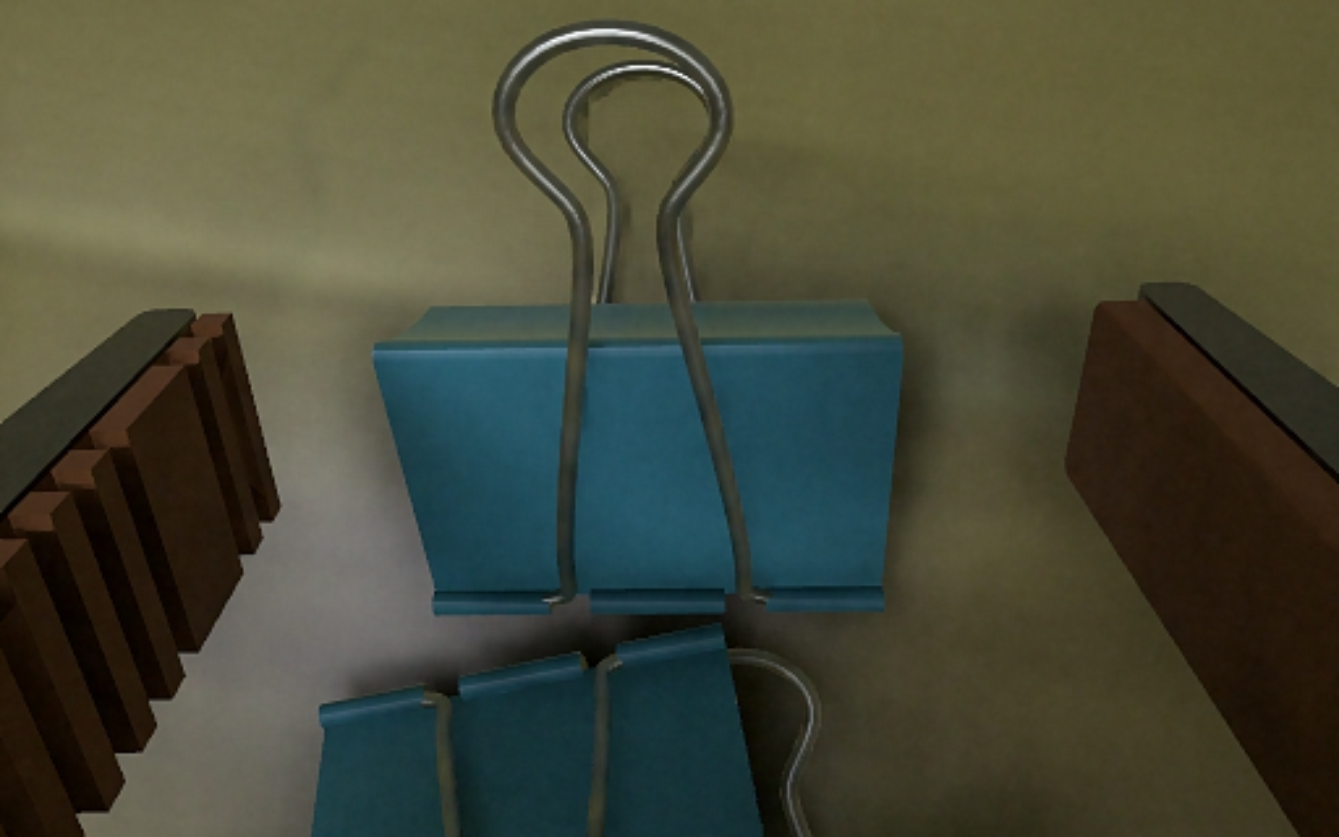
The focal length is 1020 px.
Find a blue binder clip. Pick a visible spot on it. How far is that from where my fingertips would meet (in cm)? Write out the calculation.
Where the fingertips would meet: pixel (669, 398), depth ≈ 7.4 cm
Blue binder clip: pixel (610, 448), depth ≈ 8.8 cm
Forward = object depth - fingertip depth = 8.8 - 7.4 = 1.4 cm
Right of the fingertips ≈ -0.5 cm
Down from the fingertips ≈ 0.4 cm
Straight-line distance = √(forward² + right² + down²) = √(1.4² + (-0.5)² + 0.4²) = 1.5 cm
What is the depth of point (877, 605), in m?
0.097
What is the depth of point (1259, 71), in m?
0.106
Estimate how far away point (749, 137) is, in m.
0.106
